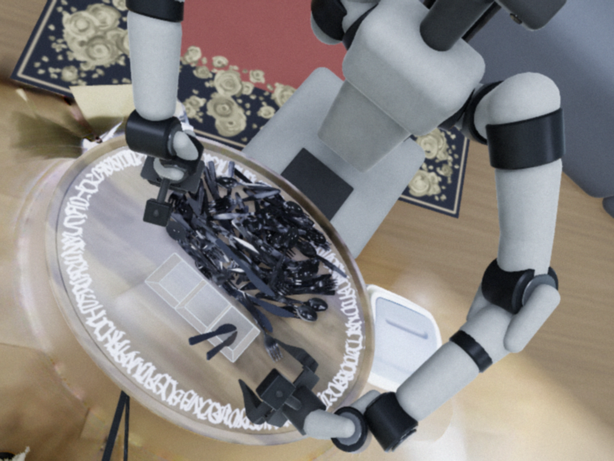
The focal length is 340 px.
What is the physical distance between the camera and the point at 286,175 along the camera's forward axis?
98.4 centimetres

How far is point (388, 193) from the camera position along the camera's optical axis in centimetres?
105.3

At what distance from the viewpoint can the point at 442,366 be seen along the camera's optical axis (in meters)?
0.493

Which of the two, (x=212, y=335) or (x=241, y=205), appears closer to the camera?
(x=212, y=335)

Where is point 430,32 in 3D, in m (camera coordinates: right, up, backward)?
(0.174, 0.278, -0.473)

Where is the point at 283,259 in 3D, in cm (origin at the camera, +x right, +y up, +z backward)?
(-5.1, -6.3, -72.6)

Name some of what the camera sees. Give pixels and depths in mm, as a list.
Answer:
- black utensil [187, 217]: 736 mm
- black tripod stand [106, 454]: 734 mm

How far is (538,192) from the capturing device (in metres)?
0.446

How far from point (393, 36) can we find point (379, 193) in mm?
595

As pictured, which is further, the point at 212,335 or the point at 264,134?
the point at 264,134

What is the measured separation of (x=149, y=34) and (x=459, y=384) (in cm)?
61.3

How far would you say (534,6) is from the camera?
1.221ft

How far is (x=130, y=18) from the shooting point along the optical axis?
0.391 metres

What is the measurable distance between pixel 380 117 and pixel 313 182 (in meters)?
0.372

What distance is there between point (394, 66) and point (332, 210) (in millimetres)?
532

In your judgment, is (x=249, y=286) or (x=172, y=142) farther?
(x=249, y=286)

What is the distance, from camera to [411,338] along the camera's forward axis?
0.864 meters

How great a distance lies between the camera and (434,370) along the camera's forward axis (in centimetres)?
49.5
